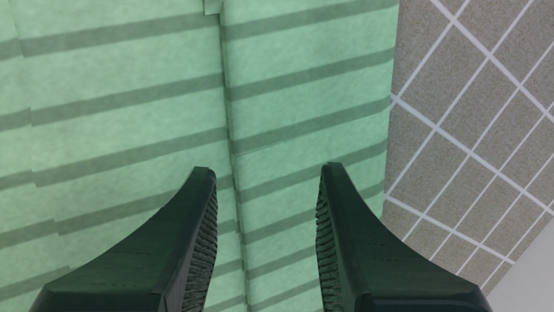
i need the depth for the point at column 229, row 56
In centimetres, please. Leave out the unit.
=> 22.3
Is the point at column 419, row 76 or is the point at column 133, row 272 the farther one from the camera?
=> point at column 419, row 76
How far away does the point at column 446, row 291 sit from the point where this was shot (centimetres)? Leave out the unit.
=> 9.5
